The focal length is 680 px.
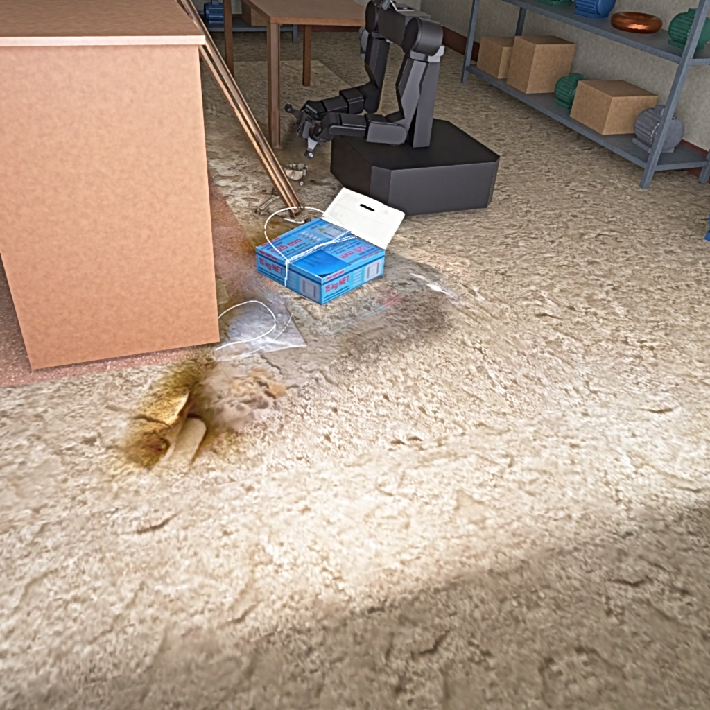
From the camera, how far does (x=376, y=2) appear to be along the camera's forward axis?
263.1cm

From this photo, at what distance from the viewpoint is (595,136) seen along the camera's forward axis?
12.162 feet

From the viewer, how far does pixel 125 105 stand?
1.613 m

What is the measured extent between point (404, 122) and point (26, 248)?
158.4cm

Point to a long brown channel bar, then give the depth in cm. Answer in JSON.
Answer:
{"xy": [246, 110], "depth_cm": 261.5}

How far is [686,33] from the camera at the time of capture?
3.218 m

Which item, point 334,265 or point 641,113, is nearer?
point 334,265

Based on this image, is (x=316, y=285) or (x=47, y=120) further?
(x=316, y=285)

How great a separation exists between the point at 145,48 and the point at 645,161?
2703mm

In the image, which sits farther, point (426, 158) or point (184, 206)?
point (426, 158)

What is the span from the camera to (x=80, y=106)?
1580 mm

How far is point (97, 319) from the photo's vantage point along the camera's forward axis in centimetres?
190.7

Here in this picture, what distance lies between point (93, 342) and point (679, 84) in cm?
282.7

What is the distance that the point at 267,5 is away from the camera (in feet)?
11.185

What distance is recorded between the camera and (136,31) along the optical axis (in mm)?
1558

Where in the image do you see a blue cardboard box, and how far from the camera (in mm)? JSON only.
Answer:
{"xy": [296, 265], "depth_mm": 2365}

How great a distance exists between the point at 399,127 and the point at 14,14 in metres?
1.477

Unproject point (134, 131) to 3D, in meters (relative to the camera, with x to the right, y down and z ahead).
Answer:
(-0.538, -0.545, 1.654)

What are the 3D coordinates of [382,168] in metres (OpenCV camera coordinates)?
(0.111, -0.751, 2.740)
